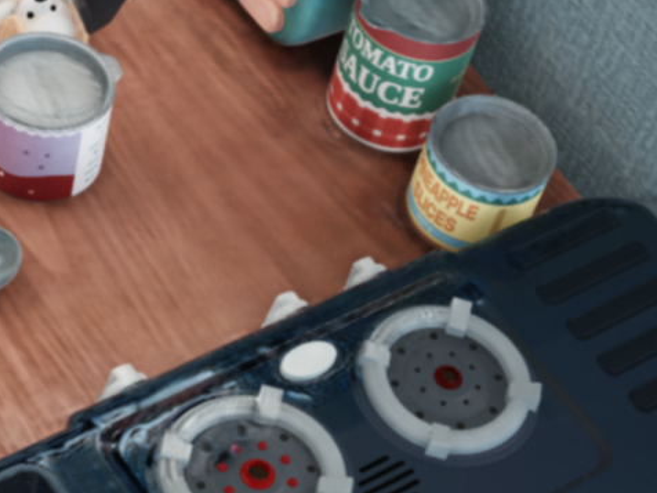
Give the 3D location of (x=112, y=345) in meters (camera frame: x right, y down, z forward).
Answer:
(-0.102, 0.047, 0.933)

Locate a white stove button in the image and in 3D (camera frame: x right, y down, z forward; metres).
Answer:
(308,366), at (-0.009, 0.054, 0.894)

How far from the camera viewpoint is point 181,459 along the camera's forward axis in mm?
845

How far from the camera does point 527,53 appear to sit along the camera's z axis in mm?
1076

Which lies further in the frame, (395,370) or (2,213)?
(2,213)

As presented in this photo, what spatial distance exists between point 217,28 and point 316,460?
308 millimetres

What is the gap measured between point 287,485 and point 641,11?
31.1 centimetres

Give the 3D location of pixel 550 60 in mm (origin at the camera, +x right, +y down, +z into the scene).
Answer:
(118, -99, 1062)

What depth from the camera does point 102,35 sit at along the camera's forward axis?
106.0 centimetres

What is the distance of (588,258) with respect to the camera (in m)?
0.98

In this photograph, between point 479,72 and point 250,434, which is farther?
point 479,72

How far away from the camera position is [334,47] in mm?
1093

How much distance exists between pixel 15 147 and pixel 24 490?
0.616ft

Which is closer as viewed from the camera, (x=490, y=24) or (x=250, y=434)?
(x=250, y=434)

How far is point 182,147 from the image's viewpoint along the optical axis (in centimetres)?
102.2

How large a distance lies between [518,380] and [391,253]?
12.6 cm

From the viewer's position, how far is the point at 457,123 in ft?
3.31

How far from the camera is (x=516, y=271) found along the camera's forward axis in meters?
0.96
